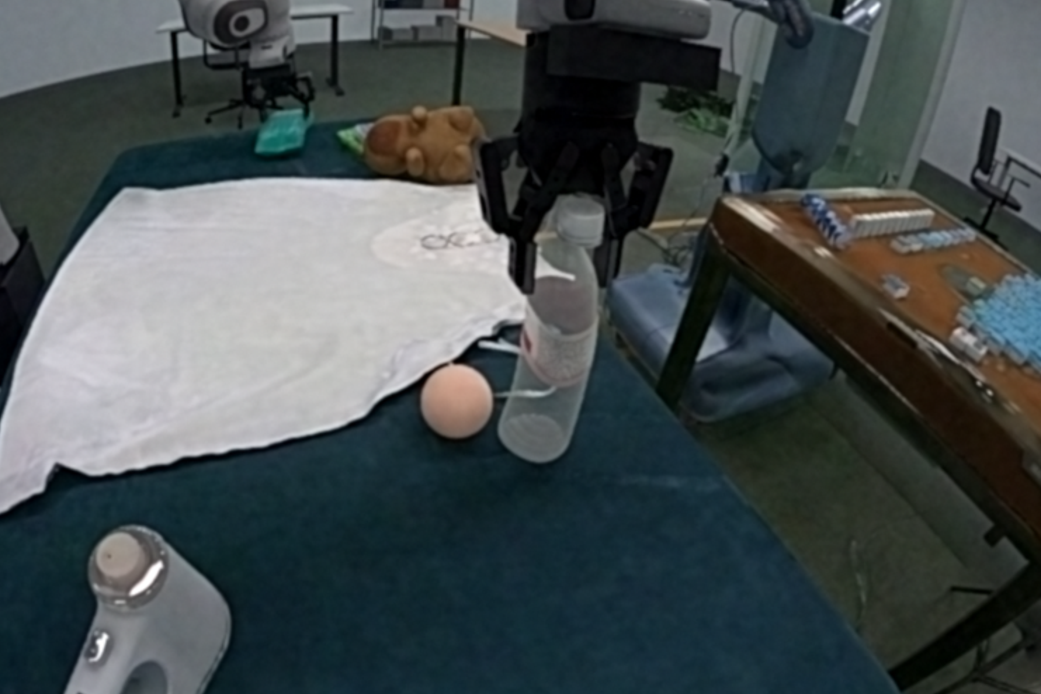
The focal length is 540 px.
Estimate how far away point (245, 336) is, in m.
0.534
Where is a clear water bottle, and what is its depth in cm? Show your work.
Position in the image: (559, 382)
Edges: (522, 329), (595, 343)
Size in pixels = √((595 - 522)² + (343 - 329)²) = 74 px
Physical size ≈ 5.6 cm
Distance from the camera = focal length · physical size / size in pixels = 540 · 5.6 / 74 = 40.9 cm
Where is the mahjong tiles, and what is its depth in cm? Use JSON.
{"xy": [1005, 323], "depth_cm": 73.8}
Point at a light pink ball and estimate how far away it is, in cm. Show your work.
Position in the image: (467, 401)
Edges: (456, 365), (456, 436)
Size in pixels = 436 - 365 = 71 px
Physical size ≈ 6.1 cm
Distance from the camera = focal length · physical size / size in pixels = 540 · 6.1 / 71 = 46.4 cm
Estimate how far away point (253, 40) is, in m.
0.867
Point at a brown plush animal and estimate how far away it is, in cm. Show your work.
Position in the image: (444, 153)
Edges: (424, 108), (424, 178)
Size in pixels = 178 - 108 = 70 px
Physical size ≈ 12.1 cm
Distance from the camera = focal length · physical size / size in pixels = 540 · 12.1 / 70 = 93.3 cm
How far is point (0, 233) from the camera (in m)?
0.552
